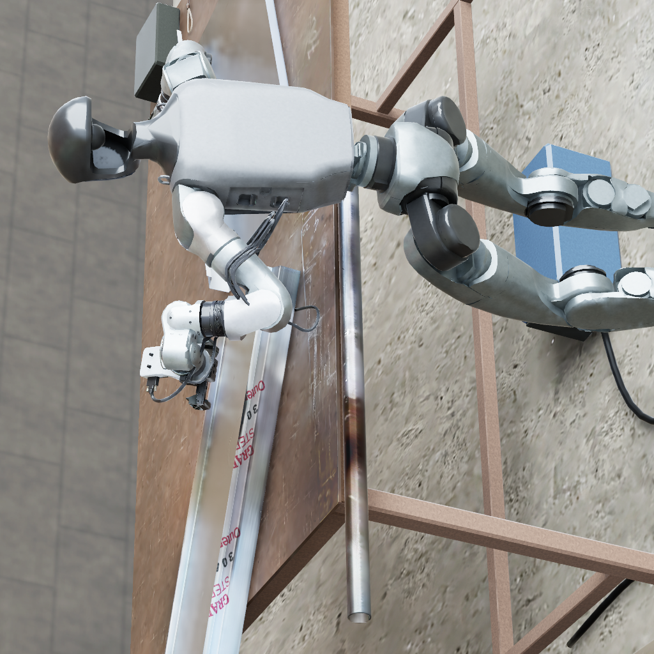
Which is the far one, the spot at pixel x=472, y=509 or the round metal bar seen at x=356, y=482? The spot at pixel x=472, y=509.
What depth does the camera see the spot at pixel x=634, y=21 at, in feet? 15.9 ft.
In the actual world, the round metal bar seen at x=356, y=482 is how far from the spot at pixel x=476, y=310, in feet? 3.5 ft.
